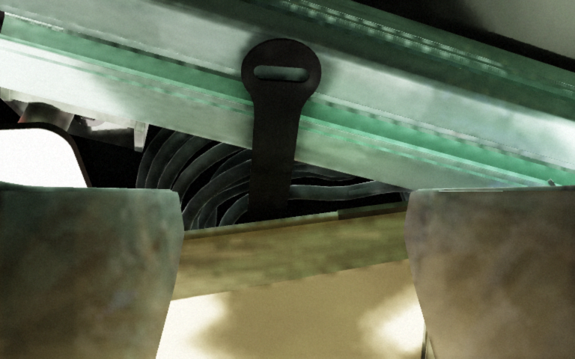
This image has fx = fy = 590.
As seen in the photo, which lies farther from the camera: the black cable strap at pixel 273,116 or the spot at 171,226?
The black cable strap at pixel 273,116

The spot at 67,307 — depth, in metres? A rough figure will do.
0.06 m

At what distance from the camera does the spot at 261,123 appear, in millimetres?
164 mm

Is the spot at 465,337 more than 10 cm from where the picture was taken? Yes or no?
No

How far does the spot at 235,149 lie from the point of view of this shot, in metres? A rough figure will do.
0.20 m

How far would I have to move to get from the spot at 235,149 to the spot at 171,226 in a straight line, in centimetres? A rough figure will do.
9 cm

